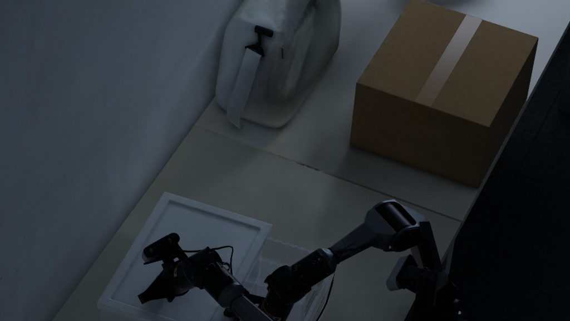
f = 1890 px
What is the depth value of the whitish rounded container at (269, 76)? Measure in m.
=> 4.47
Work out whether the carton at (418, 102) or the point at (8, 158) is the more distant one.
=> carton at (418, 102)
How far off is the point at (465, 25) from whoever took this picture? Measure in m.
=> 4.56
